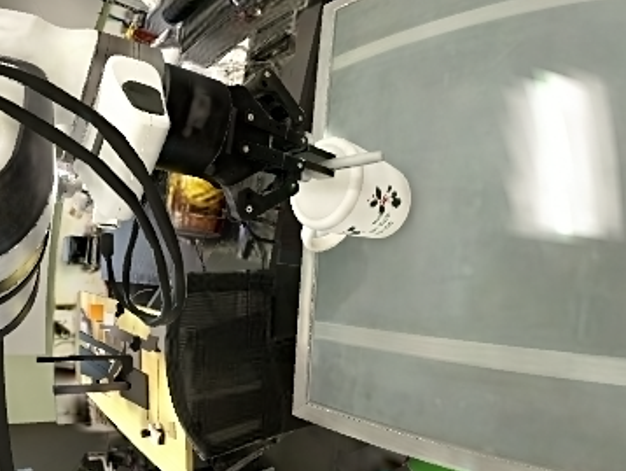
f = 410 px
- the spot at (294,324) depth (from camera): 1.24 m.
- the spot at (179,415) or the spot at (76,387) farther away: The spot at (76,387).
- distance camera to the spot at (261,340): 1.12 m.
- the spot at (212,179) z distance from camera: 0.29 m.
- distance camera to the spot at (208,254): 1.78 m.
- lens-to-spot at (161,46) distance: 1.59 m.
